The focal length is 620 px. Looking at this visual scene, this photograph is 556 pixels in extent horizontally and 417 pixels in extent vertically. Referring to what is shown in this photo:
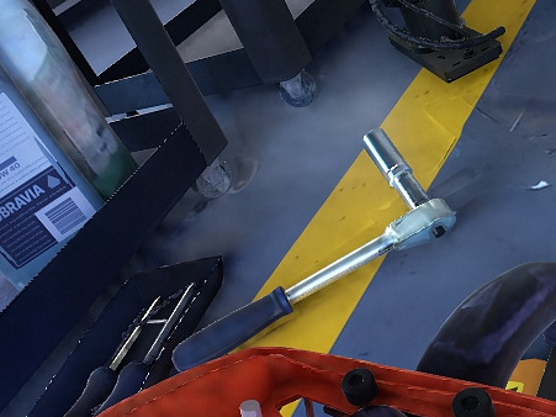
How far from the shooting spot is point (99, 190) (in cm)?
65.8

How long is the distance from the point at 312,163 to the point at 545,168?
25.9cm

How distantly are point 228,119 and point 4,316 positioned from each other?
512 mm

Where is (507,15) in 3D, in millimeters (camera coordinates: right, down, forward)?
(285, -239, 761)

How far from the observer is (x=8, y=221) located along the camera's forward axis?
0.533 meters

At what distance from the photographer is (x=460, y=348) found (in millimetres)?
217

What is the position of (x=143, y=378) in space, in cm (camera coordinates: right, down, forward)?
(-10.2, 12.9, 47.0)

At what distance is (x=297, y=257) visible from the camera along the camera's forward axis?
0.545 m

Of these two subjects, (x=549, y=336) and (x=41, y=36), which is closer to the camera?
(x=549, y=336)

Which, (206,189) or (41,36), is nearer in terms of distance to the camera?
(41,36)

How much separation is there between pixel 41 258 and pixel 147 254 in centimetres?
14.6

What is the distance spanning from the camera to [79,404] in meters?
0.473

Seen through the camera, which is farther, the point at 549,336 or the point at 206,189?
the point at 206,189

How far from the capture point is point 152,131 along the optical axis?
2.417 feet

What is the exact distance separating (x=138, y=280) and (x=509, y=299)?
0.404 metres

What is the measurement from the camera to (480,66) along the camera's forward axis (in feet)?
2.230

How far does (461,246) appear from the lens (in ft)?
1.506
